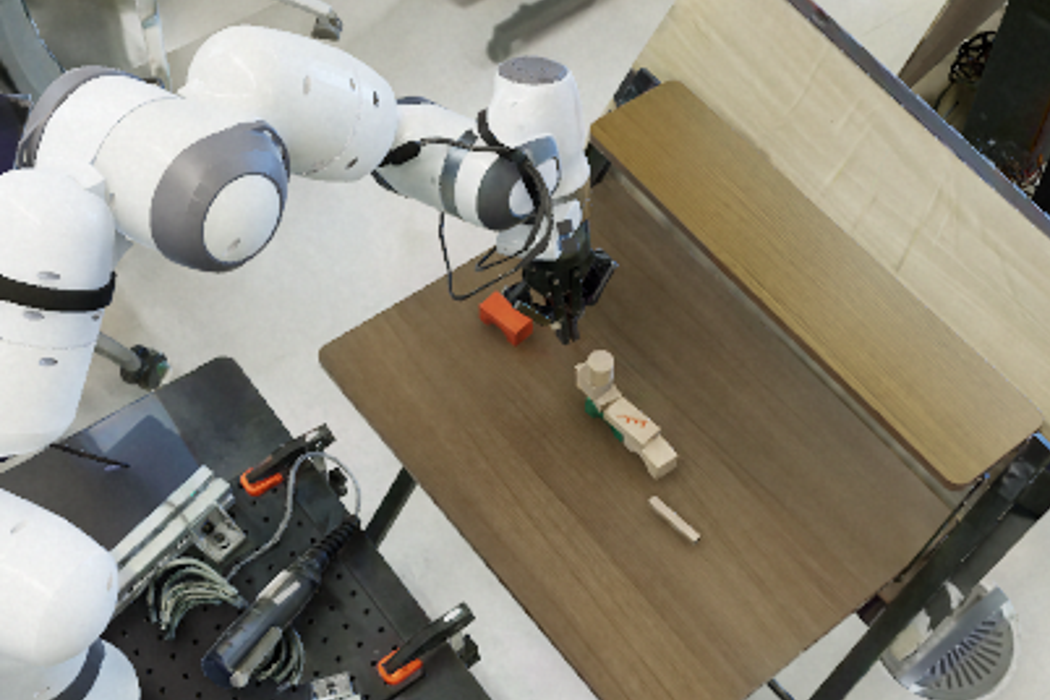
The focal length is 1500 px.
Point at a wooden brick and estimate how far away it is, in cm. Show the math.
Location: (633, 432)
Opposite edges: (611, 405), (652, 440)
Size in the image = √((652 − 611)² + (440 − 405)²) = 54 px
Actual size ≈ 6.3 cm
Distance = focal length × actual size / size in the image = 1500 × 6.3 / 54 = 175.0 cm
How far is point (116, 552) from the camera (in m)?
1.504
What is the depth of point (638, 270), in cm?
185.4
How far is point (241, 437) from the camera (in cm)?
165.2
